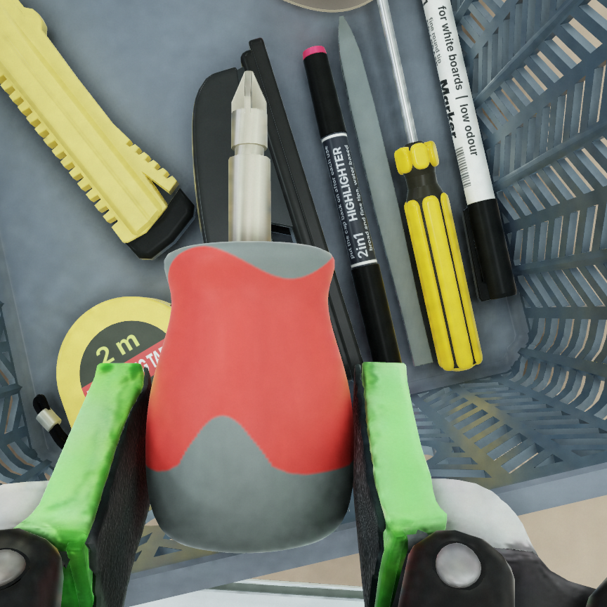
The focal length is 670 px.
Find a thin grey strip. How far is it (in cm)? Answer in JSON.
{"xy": [408, 303], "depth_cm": 26.2}
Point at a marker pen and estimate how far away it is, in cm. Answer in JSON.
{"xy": [484, 219], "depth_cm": 25.4}
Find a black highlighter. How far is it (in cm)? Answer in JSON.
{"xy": [371, 288], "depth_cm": 25.4}
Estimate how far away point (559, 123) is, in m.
0.20
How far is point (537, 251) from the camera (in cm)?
23.9
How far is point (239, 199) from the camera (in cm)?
11.0
